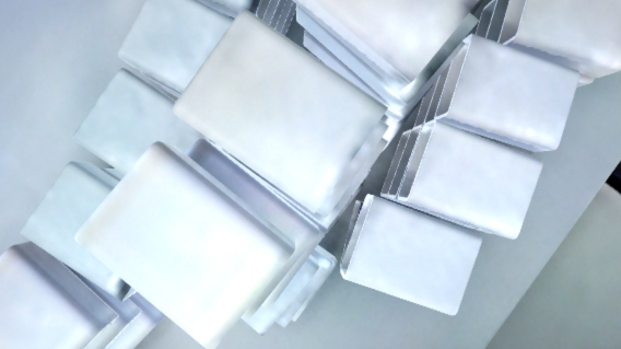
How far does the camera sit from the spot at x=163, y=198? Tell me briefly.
Roughly 14.2 cm.
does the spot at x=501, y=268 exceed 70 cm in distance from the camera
no
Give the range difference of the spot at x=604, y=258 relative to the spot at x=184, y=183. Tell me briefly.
Around 18.0 cm deeper.
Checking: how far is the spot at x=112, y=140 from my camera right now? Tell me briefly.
The camera is 20.9 cm from the spot at x=112, y=140.
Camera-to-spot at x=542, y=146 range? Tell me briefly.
I'd say 21.6 cm.
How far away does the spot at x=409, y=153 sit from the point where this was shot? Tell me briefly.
25.7 cm, roughly.
